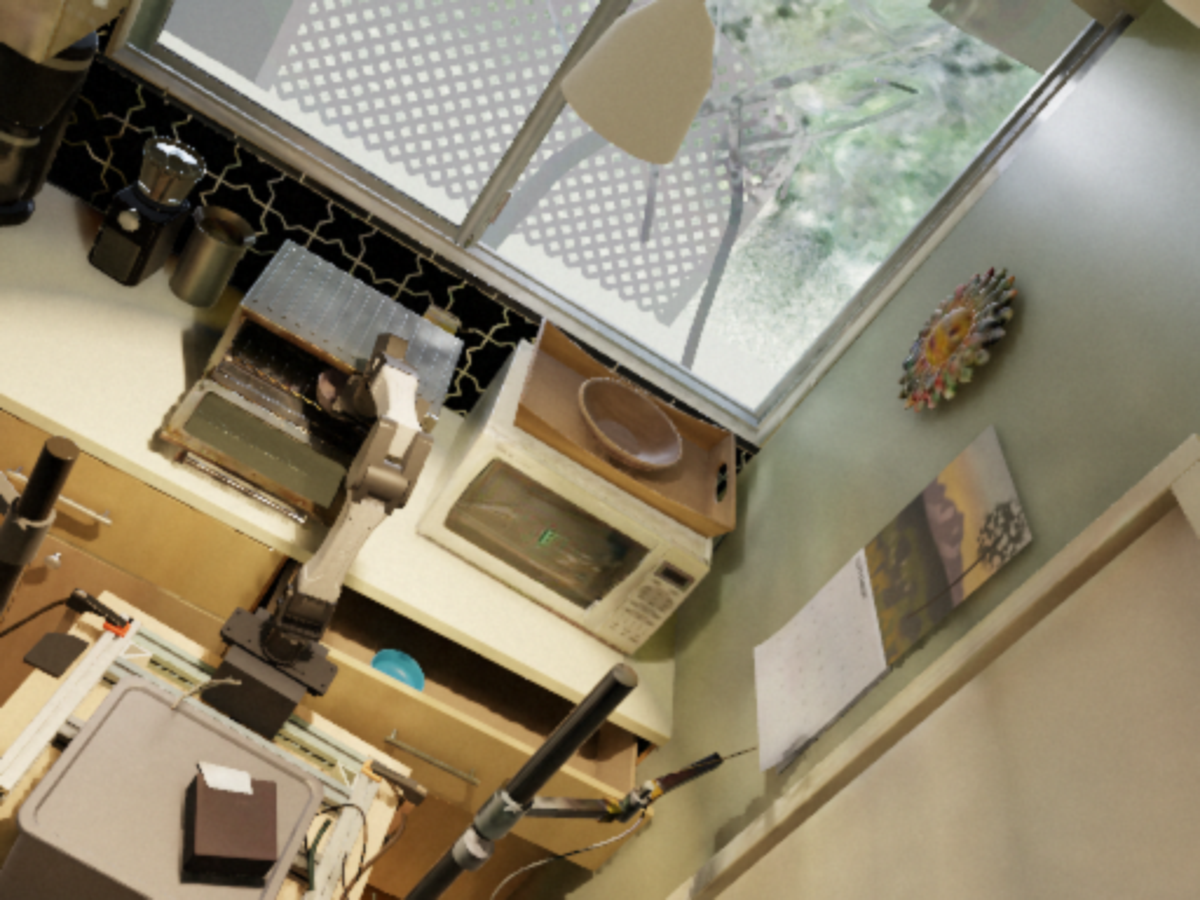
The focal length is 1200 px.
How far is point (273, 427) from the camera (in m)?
2.28
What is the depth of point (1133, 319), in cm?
173.0
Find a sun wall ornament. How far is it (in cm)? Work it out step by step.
Position in the image: (926, 369)
Endpoints: (904, 402), (1009, 276)
Span in pixels = √((1009 − 904)² + (402 − 276)²) = 164 px
Physical span ≈ 28.3 cm
Distance from the camera = focal length × physical span / span in pixels = 1200 × 28.3 / 164 = 207.1 cm
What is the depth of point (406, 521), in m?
2.41
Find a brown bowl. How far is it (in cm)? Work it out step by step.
Position in the image: (610, 423)
Endpoints: (584, 382), (670, 467)
Span in pixels = √((670 − 584)² + (467 − 382)²) = 121 px
Physical span ≈ 25.0 cm
Distance from the camera = focal length × physical span / span in pixels = 1200 × 25.0 / 121 = 247.9 cm
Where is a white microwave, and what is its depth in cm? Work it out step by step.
Position in the image: (486, 486)
Endpoints: (459, 428), (690, 592)
Span in pixels = √((690 − 459)² + (592 − 428)²) = 283 px
Physical span ≈ 58.9 cm
Distance from the camera = focal length × physical span / span in pixels = 1200 × 58.9 / 283 = 249.8 cm
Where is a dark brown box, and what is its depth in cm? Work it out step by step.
Position in the image: (228, 805)
Endpoints: (229, 874), (235, 768)
Span in pixels = √((235 − 229)² + (874 − 768)²) = 106 px
Physical span ≈ 14.3 cm
Distance from the camera = focal length × physical span / span in pixels = 1200 × 14.3 / 106 = 161.9 cm
